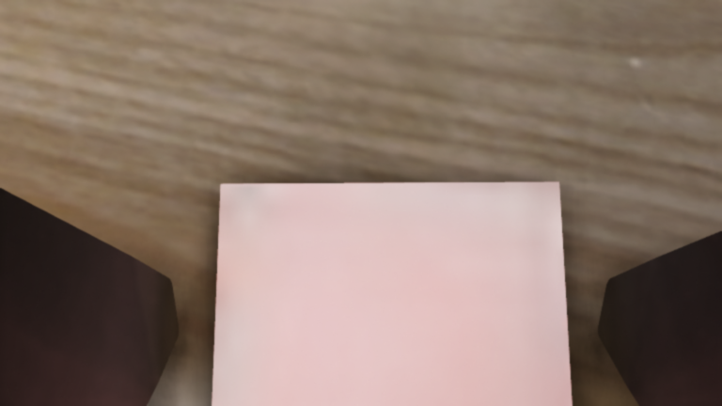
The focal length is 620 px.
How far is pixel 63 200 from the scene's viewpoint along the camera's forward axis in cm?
11.9

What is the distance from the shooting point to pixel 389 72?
124 millimetres

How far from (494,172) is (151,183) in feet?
0.218

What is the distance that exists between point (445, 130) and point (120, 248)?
6.6cm

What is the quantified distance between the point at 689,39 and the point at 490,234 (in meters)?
0.061

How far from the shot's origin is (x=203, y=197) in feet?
0.390

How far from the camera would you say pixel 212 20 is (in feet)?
0.415

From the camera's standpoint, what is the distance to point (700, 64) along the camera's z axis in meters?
0.125

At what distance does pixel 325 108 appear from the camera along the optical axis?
0.123 m

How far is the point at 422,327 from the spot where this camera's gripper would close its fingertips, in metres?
0.007

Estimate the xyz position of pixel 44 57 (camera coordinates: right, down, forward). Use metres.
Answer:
(-0.064, -0.029, 0.125)

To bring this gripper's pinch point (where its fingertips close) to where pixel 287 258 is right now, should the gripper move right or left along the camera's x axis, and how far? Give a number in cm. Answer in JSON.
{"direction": "left", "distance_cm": 1.8}

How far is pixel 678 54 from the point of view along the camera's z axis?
0.410 ft

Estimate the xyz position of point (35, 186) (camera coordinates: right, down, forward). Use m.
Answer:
(-0.063, -0.003, 0.119)

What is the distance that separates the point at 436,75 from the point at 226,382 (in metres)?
0.071

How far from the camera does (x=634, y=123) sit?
12.2 centimetres

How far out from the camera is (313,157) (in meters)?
0.121

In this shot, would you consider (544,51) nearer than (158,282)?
No

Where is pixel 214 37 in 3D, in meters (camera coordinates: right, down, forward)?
(-0.030, -0.034, 0.126)

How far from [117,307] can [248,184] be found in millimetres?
35

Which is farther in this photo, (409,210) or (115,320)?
(409,210)

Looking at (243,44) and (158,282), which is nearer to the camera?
(158,282)

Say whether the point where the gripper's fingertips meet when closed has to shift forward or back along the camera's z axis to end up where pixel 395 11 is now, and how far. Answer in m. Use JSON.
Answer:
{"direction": "forward", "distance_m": 0.018}

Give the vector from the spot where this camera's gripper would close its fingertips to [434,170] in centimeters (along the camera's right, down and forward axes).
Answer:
(0.9, -2.4, 1.2)
